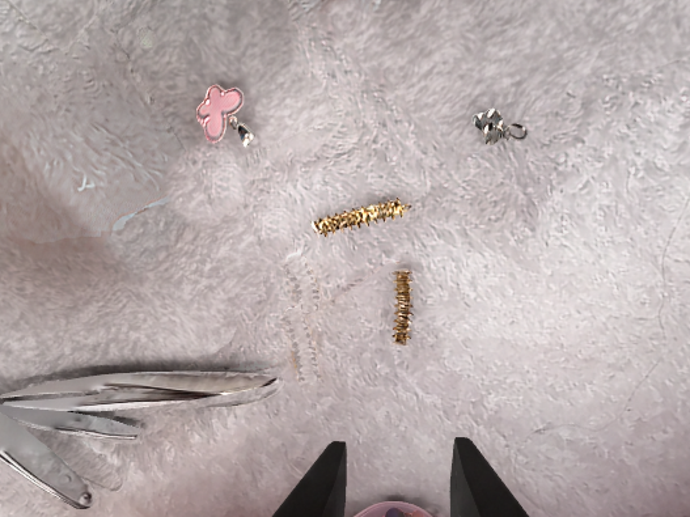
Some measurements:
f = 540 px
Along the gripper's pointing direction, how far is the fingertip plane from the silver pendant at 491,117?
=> roughly 0.057 m
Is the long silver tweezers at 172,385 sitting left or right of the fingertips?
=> left
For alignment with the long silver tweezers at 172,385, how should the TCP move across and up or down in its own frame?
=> 0.073 m to the left and 0.022 m down
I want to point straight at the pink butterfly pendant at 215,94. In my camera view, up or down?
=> up
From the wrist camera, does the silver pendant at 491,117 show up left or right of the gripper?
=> right
